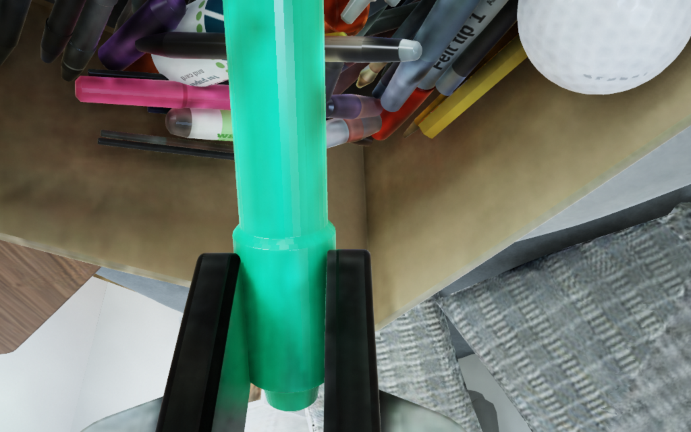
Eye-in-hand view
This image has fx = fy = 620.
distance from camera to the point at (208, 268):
9.1 centimeters
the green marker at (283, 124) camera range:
8.5 centimeters
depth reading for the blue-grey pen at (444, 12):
17.8 centimeters
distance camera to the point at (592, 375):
108.0 centimeters
